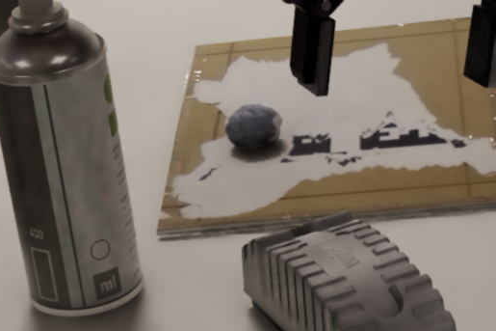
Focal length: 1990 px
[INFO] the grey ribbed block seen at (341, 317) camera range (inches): 38
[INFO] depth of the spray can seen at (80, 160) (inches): 41
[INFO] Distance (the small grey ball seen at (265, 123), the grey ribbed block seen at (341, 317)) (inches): 12
